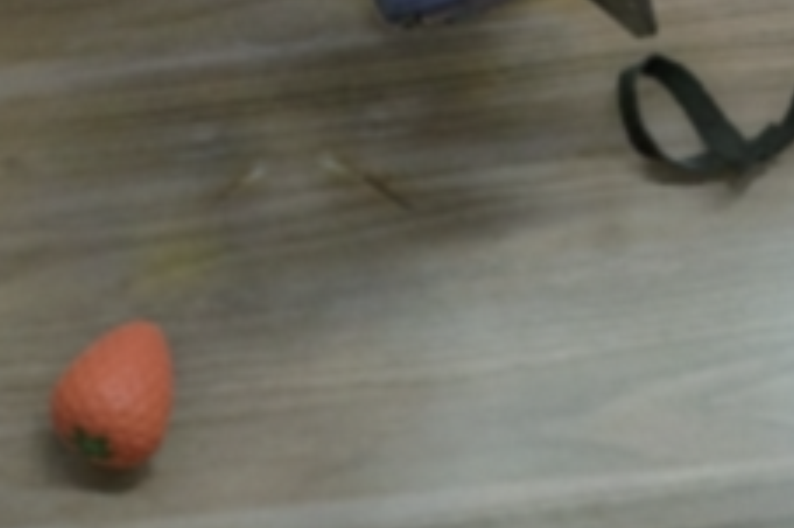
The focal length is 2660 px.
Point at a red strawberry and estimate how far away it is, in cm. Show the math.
Location: (134, 382)
Edges: (73, 447), (167, 353)
Span in pixels = √((167 - 73)² + (447 - 353)²) = 133 px
Physical span ≈ 4.5 cm
Depth = focal length · physical span / span in pixels = 2660 · 4.5 / 133 = 90.0 cm
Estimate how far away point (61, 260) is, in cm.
97.2
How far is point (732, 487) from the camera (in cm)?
91.5
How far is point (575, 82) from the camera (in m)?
0.983
